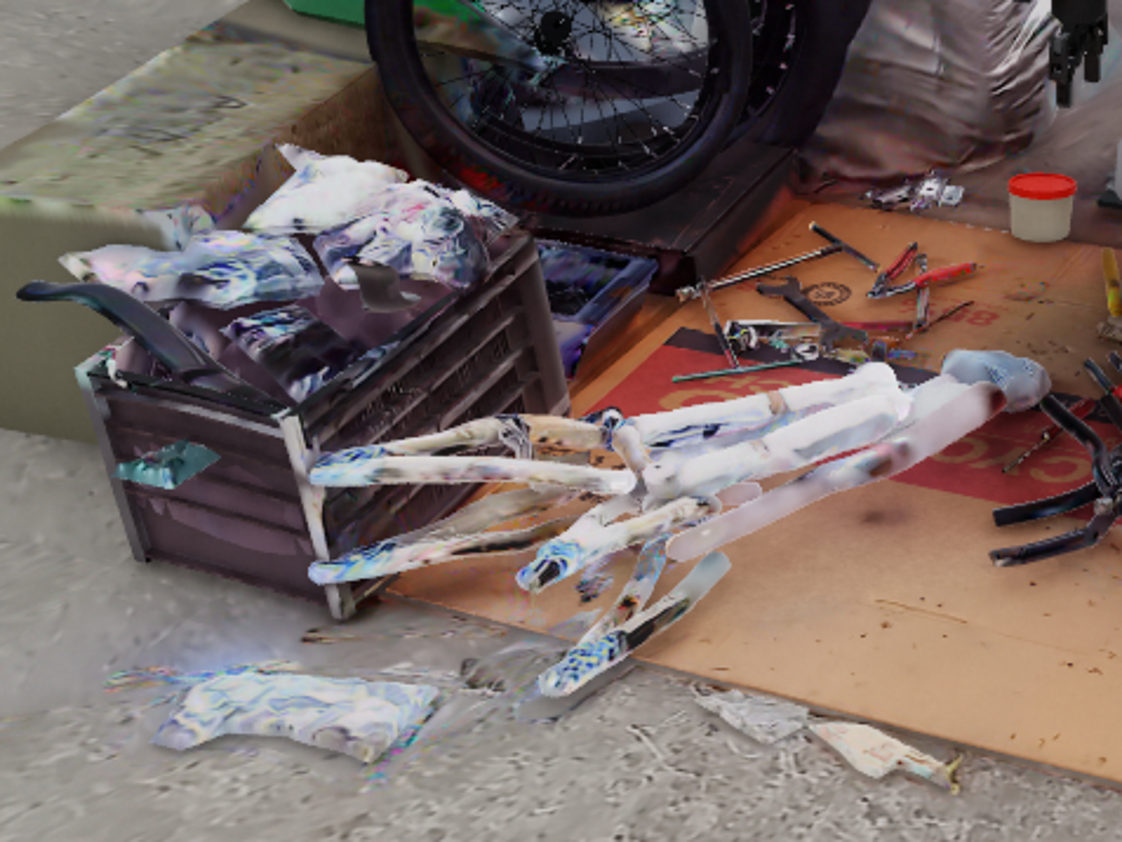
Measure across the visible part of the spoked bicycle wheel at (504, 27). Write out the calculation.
Actual span ≈ 57.2 cm
Endpoints: (365, 27), (752, 27)
Apparent span = 752 - 365 = 387 px
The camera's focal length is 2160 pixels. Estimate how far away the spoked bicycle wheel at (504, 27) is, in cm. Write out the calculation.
Depth = focal length × actual span / apparent span = 2160 × 57.2 / 387 = 319.3 cm
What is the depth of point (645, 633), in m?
2.461
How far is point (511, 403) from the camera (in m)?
2.812
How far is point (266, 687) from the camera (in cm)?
245.1
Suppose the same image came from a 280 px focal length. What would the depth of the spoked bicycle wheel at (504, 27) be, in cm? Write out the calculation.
Depth = focal length × actual span / apparent span = 280 × 57.2 / 387 = 41.4 cm
